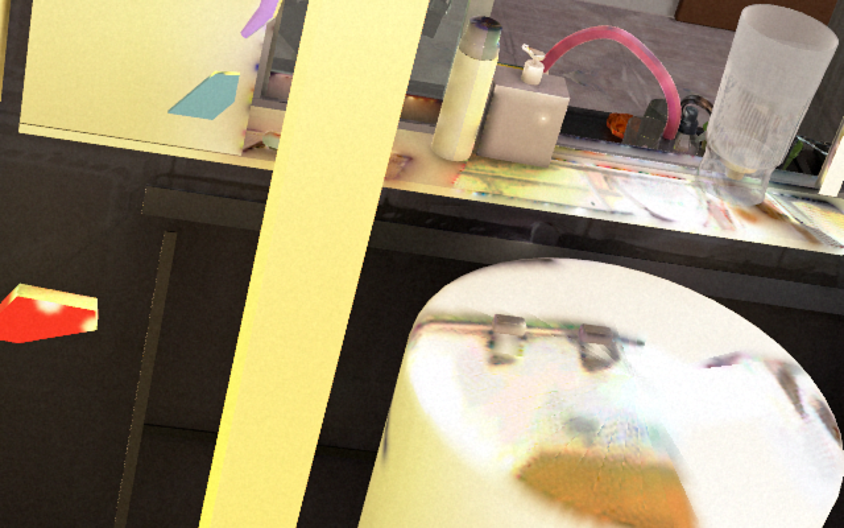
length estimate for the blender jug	0.3 m.
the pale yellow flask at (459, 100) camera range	2.3 m.
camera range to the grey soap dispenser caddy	2.4 m.
